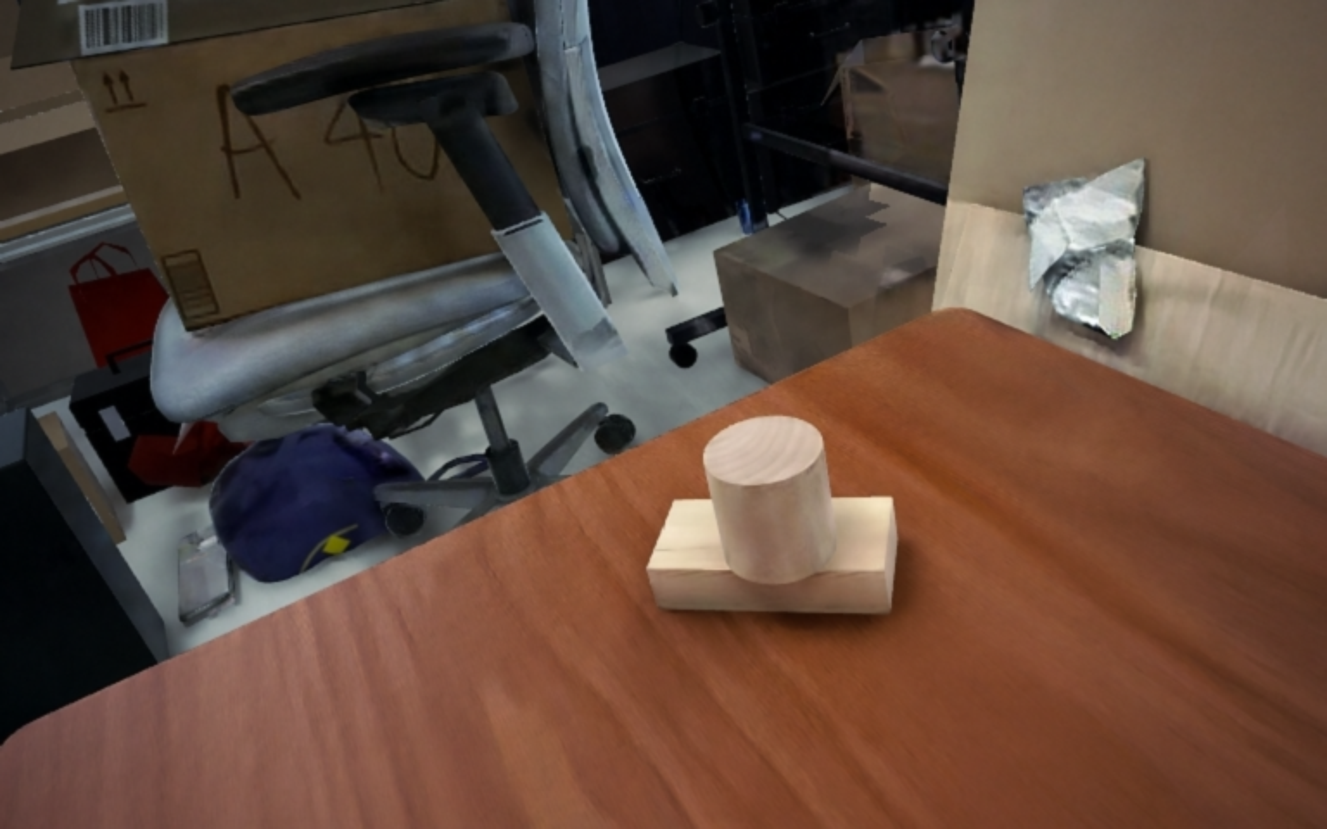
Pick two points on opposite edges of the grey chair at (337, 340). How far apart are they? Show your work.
Real size ≈ 41.8 cm
Edge pixels: (167, 417), (563, 240)
Size in pixels = √((563 - 167)² + (417 - 240)²) = 434 px
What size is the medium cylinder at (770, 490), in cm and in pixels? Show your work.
Real size ≈ 4.1 cm
Edge pixels: (756, 418), (789, 583)
Size in pixels = √((789 - 756)² + (583 - 418)²) = 168 px
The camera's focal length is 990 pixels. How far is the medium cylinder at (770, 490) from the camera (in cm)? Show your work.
Depth = focal length · real size / size in pixels = 990 · 4.1 / 168 = 24.2 cm
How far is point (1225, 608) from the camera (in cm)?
21.9
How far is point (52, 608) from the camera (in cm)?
132.8
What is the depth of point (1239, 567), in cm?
22.9
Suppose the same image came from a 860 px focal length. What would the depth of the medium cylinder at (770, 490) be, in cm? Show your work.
Depth = focal length · real size / size in pixels = 860 · 4.1 / 168 = 21.0 cm
